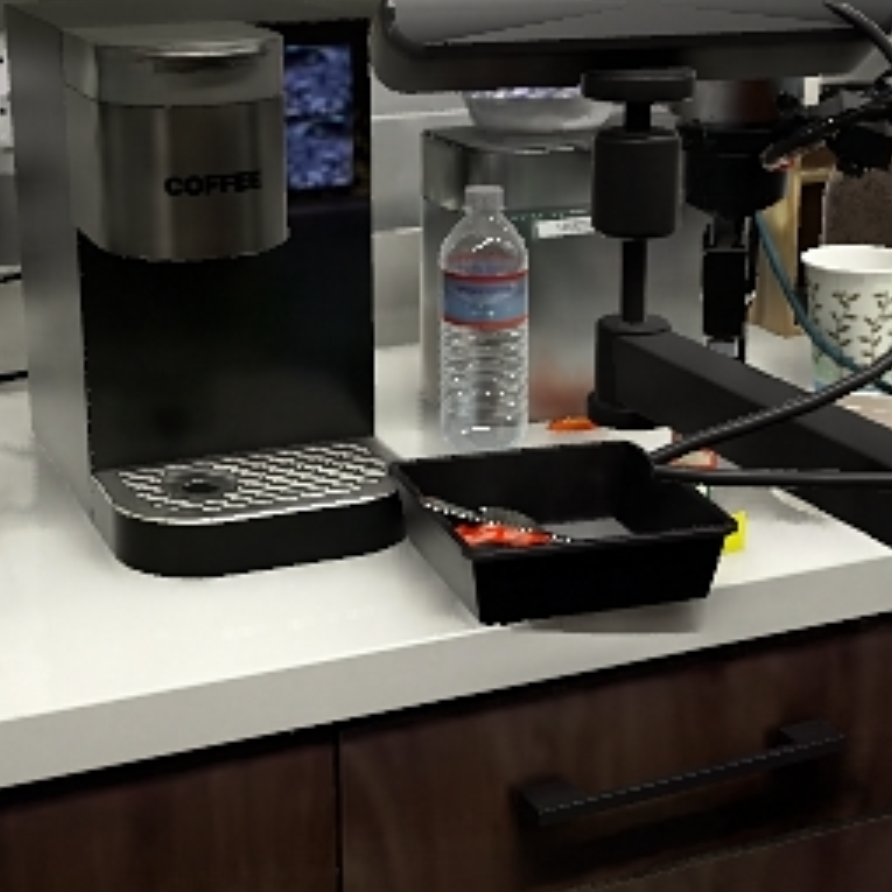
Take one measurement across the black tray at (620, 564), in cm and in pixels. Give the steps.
Real size ≈ 20.2 cm
Edge pixels: (413, 546), (730, 514)
Size in pixels = √((730 − 413)² + (546 − 514)²) = 319 px
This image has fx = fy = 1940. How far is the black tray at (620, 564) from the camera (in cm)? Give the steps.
Distance = focal length × real size / size in pixels = 1940 × 20.2 / 319 = 122.8 cm
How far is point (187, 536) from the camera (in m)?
1.193
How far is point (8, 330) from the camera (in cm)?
158.4
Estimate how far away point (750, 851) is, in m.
1.255
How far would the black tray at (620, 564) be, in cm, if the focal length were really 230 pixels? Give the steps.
Distance = focal length × real size / size in pixels = 230 × 20.2 / 319 = 14.6 cm
